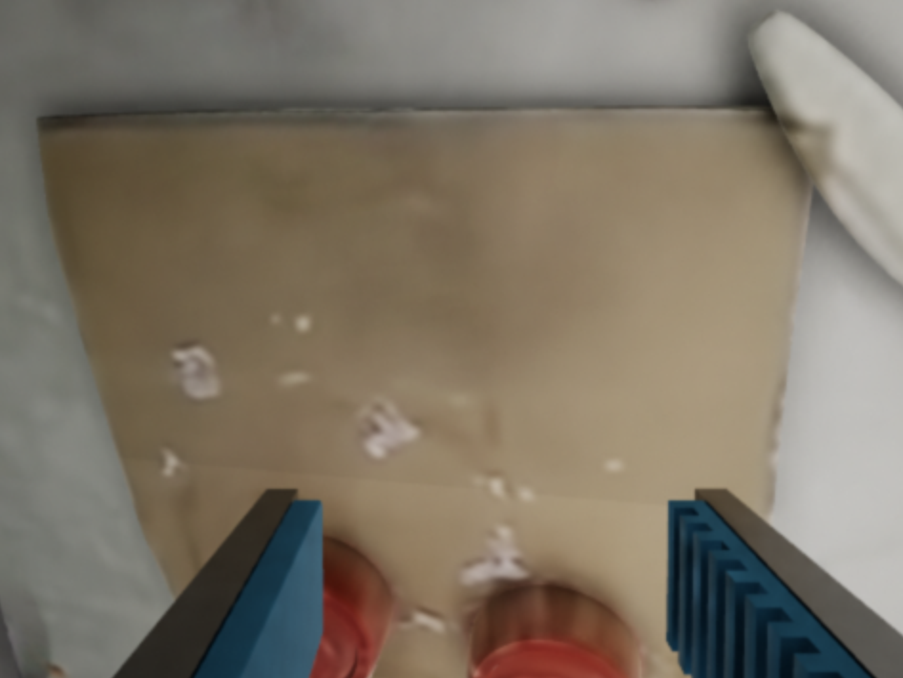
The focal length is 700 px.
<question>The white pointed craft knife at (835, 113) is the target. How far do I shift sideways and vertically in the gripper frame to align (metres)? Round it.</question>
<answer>0.05 right, then 0.06 up</answer>
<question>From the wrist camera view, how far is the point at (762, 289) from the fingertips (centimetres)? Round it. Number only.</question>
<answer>7</answer>
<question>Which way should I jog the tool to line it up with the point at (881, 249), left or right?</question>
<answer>right</answer>
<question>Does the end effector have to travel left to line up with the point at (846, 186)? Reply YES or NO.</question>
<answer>NO</answer>
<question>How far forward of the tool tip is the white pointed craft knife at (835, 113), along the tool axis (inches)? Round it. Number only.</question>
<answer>1</answer>
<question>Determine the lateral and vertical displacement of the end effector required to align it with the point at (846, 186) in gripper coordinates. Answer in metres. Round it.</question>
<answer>0.06 right, then 0.04 up</answer>
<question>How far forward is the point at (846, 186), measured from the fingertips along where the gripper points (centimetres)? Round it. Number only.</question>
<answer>3</answer>
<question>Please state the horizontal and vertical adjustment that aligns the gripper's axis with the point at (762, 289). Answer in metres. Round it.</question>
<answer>0.05 right, then 0.03 up</answer>
